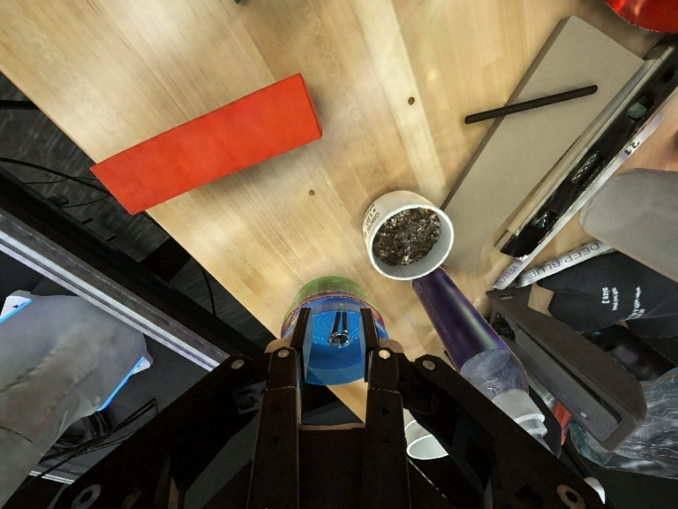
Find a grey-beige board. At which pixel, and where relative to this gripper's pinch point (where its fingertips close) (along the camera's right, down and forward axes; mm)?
(532, 133), offset (182, -154, 69)

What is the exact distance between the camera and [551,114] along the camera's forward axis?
0.214 metres

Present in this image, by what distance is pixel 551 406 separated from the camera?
0.306 meters

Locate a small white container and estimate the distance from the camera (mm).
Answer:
[384, 212], 214 mm

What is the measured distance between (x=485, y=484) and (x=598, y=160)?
0.317 metres

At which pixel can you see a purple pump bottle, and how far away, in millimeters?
(480,362), 187 millimeters

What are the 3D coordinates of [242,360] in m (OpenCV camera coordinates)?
(-0.041, 0.045, 0.102)

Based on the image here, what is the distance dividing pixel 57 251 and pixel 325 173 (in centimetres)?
33.0

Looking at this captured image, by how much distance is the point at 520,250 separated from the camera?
0.283 metres

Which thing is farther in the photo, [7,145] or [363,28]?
[7,145]

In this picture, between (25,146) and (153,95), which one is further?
(25,146)

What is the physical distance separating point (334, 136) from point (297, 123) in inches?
3.19

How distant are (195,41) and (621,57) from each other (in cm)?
34.4

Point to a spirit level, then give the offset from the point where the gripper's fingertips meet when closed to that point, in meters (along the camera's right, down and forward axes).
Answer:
(657, 92), offset (0.279, -0.183, 0.055)

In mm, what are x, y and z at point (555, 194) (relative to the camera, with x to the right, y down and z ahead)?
(227, -62, 250)

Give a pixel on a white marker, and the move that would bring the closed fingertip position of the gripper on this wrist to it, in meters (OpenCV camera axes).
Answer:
(534, 274), offset (0.257, -0.016, 0.158)

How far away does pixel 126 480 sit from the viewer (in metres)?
0.062

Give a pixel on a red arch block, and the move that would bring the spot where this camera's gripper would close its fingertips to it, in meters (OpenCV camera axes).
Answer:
(142, 186), offset (-0.132, -0.088, 0.010)

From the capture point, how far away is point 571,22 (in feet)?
0.600

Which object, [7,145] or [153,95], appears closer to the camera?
[153,95]

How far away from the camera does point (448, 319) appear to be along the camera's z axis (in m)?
0.229

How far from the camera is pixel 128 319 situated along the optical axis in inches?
12.58

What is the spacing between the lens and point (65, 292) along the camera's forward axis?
0.305 meters
